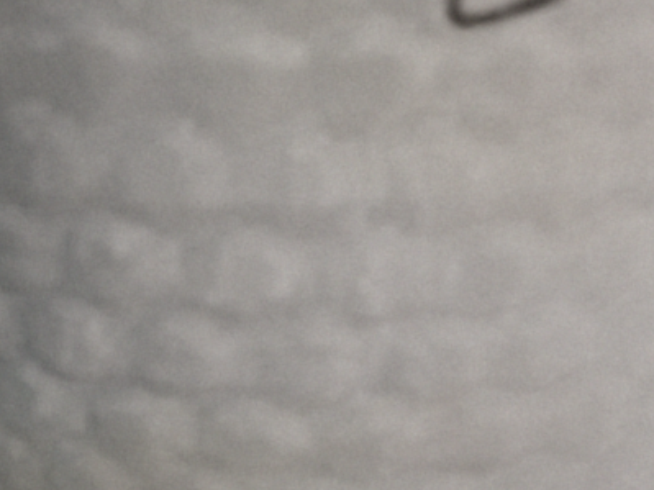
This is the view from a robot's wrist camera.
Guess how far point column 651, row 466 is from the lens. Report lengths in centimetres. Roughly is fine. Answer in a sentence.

In camera coordinates, point column 651, row 466 has a depth of 6 centimeters.

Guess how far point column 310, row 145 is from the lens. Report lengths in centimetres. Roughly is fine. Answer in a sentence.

In camera coordinates, point column 310, row 145 has a depth of 5 centimeters.

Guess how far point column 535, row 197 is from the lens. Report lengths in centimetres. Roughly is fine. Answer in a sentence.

In camera coordinates, point column 535, row 197 has a depth of 5 centimeters.

